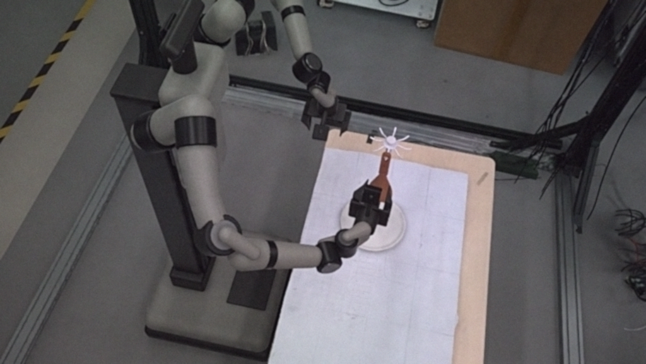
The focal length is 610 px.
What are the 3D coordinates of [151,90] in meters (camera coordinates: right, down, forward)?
(-0.419, -0.224, 1.488)

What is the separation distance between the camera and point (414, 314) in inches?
70.33

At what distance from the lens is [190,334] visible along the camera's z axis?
2.232 metres

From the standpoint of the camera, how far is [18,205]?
2724mm

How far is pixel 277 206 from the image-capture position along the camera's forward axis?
2755 millimetres

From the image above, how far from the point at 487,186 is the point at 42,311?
5.803 ft

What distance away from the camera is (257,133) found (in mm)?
2997

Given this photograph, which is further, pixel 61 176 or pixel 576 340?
pixel 61 176

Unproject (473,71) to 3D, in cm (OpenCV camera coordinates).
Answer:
(80.9, -59.5, 328.7)

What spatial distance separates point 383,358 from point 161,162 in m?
0.825

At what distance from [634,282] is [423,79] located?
1.408 metres

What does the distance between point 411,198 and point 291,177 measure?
94.3 cm

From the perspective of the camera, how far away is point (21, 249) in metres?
2.597

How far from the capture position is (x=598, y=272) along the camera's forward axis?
8.558 feet

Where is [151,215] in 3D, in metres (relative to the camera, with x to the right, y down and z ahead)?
(-0.759, 0.150, 2.710)

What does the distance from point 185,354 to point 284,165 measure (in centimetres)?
97.6

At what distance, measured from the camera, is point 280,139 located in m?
2.978

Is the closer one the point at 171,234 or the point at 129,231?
the point at 171,234

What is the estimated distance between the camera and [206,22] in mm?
1475

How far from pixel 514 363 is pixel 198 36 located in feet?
5.666

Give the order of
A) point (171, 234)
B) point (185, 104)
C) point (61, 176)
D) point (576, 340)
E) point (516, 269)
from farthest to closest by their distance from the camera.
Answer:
point (61, 176), point (516, 269), point (576, 340), point (171, 234), point (185, 104)

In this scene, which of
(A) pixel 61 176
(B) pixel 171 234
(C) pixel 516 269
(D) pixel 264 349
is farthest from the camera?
(A) pixel 61 176

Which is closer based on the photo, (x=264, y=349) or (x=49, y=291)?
(x=264, y=349)
